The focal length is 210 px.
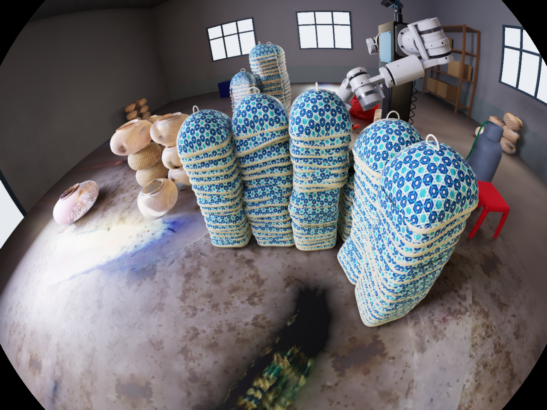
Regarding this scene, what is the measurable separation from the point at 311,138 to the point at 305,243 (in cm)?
55.0

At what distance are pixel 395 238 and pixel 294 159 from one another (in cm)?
45.1

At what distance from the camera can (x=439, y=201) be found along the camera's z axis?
31.9cm

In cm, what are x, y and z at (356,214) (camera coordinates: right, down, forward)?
(31.7, 3.5, 76.8)

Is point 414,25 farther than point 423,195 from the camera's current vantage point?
Yes

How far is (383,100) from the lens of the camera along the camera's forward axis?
1.026 metres

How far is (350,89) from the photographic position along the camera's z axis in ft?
2.517

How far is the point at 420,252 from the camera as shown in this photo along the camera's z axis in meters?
0.388

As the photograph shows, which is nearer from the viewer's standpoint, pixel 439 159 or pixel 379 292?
pixel 439 159

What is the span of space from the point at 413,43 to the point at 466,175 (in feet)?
2.136

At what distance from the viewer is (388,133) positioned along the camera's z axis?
49.8 centimetres

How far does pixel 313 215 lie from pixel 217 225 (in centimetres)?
45.8

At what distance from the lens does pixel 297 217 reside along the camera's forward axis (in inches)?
36.06

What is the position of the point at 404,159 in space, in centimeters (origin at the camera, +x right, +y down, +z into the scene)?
(28.6, -9.9, 39.2)

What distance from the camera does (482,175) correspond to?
1.114 m

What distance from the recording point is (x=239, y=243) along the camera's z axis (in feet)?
3.579

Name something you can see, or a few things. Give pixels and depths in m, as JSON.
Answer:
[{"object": "basket", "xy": [213, 135], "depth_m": 0.690}]

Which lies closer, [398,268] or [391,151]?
[398,268]
